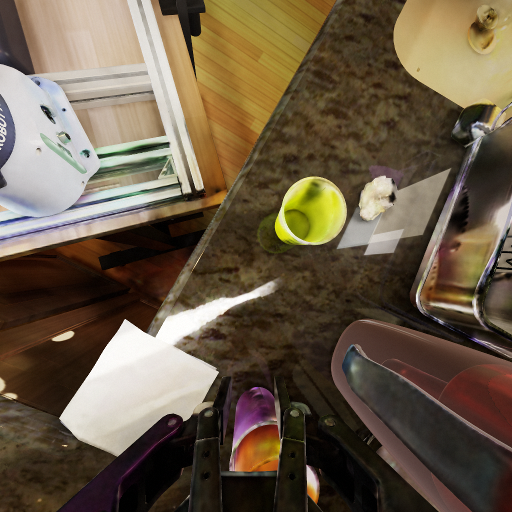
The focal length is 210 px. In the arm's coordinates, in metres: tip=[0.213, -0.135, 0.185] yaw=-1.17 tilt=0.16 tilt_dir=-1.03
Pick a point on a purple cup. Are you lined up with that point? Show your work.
Purple cup: pixel (248, 417)
Spot straight below the gripper: (238, 331)
Gap right in the picture ≈ 0.008 m
Gap up in the picture ≈ -0.081 m
Picture right, in the arm's axes = (cos(yaw), sin(yaw)) = (cos(-1.17), sin(-1.17)) = (0.390, -0.921)
Picture up, in the arm's axes = (-sin(yaw), cos(yaw)) = (0.921, 0.390)
Move = gap right × picture right + gap up × picture up = 0.008 × (0.390, -0.921) + (-0.081) × (0.921, 0.390) = (-0.071, -0.039) m
Target = tip + move = (0.213, -0.135) + (-0.071, -0.039) = (0.142, -0.174) m
Distance to move = √((-0.071)² + (-0.039)²) = 0.081 m
Lined up (within 0.02 m)? 0.081 ≥ 0.02, so no
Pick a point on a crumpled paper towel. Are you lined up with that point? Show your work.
Crumpled paper towel: pixel (373, 201)
Spot straight below the gripper: (238, 331)
Gap right in the picture ≈ 0.201 m
Gap up in the picture ≈ 0.196 m
Picture right, in the arm's axes = (cos(yaw), sin(yaw)) = (cos(-1.17), sin(-1.17)) = (0.390, -0.921)
Picture up, in the arm's axes = (-sin(yaw), cos(yaw)) = (0.921, 0.390)
Move = gap right × picture right + gap up × picture up = 0.201 × (0.390, -0.921) + 0.196 × (0.921, 0.390) = (0.259, -0.109) m
Target = tip + move = (0.213, -0.135) + (0.259, -0.109) = (0.472, -0.244) m
Distance to move = √(0.259² + (-0.109)²) = 0.281 m
Lined up (within 0.02 m)? 0.281 ≥ 0.02, so no
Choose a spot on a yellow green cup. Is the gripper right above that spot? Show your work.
Yellow green cup: pixel (305, 206)
Spot straight below the gripper: (238, 331)
Gap right in the picture ≈ 0.097 m
Gap up in the picture ≈ 0.185 m
Picture right, in the arm's axes = (cos(yaw), sin(yaw)) = (cos(-1.17), sin(-1.17)) = (0.390, -0.921)
Picture up, in the arm's axes = (-sin(yaw), cos(yaw)) = (0.921, 0.390)
Move = gap right × picture right + gap up × picture up = 0.097 × (0.390, -0.921) + 0.185 × (0.921, 0.390) = (0.208, -0.017) m
Target = tip + move = (0.213, -0.135) + (0.208, -0.017) = (0.421, -0.152) m
Distance to move = √(0.208² + (-0.017)²) = 0.209 m
Lined up (within 0.02 m)? 0.209 ≥ 0.02, so no
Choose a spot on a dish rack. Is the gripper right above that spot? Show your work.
Dish rack: pixel (469, 270)
Spot straight below the gripper: (238, 331)
Gap right in the picture ≈ 0.288 m
Gap up in the picture ≈ 0.092 m
Picture right, in the arm's axes = (cos(yaw), sin(yaw)) = (cos(-1.17), sin(-1.17)) = (0.390, -0.921)
Picture up, in the arm's axes = (-sin(yaw), cos(yaw)) = (0.921, 0.390)
Move = gap right × picture right + gap up × picture up = 0.288 × (0.390, -0.921) + 0.092 × (0.921, 0.390) = (0.197, -0.229) m
Target = tip + move = (0.213, -0.135) + (0.197, -0.229) = (0.410, -0.364) m
Distance to move = √(0.197² + (-0.229)²) = 0.302 m
Lined up (within 0.02 m)? 0.302 ≥ 0.02, so no
